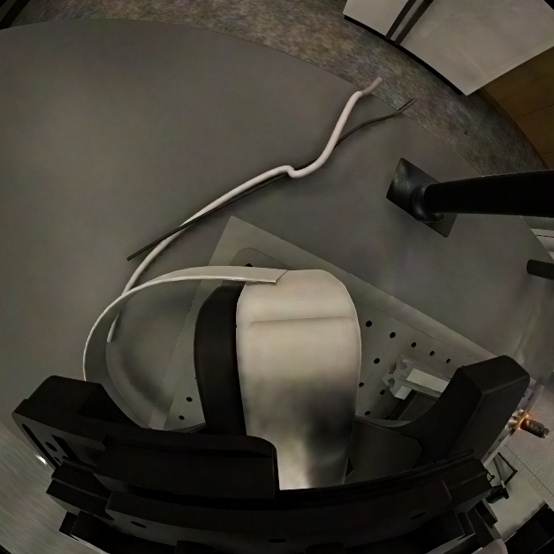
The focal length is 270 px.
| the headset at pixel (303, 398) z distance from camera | 10.2 centimetres |
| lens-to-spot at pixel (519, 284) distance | 21.1 centimetres |
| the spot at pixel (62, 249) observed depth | 18.9 centimetres |
